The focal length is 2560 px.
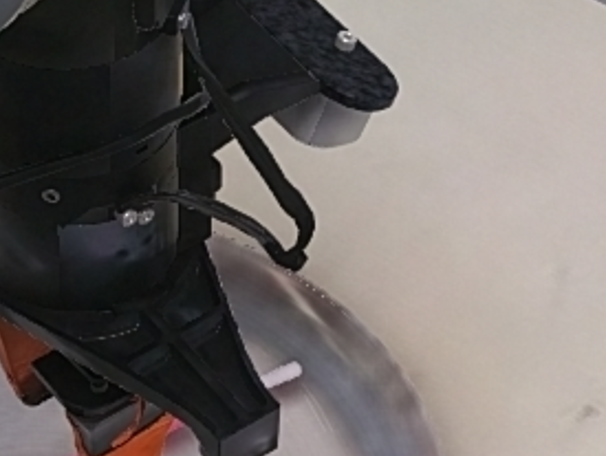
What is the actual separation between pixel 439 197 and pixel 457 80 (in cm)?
6.3

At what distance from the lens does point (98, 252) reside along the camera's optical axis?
2.203ft

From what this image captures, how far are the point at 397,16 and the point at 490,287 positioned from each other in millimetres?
144

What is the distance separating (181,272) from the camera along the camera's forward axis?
69.7 centimetres

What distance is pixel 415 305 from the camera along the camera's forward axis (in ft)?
2.873

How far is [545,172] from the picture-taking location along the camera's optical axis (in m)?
0.925

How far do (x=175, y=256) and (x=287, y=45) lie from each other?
0.216 feet

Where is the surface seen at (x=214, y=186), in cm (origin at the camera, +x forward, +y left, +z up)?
(71.5, 2.5, 1.2)

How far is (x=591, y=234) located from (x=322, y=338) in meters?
0.115

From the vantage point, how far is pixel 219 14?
2.326 ft

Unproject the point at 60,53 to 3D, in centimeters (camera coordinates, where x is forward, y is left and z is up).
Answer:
(61.5, 5.8, 4.2)

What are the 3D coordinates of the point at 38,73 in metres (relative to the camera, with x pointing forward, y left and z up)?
(0.621, 0.064, 0.038)

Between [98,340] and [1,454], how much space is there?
0.473 feet

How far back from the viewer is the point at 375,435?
82.7cm

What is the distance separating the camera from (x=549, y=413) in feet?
2.771

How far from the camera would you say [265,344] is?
85.5cm

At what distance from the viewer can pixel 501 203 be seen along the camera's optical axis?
0.913 m
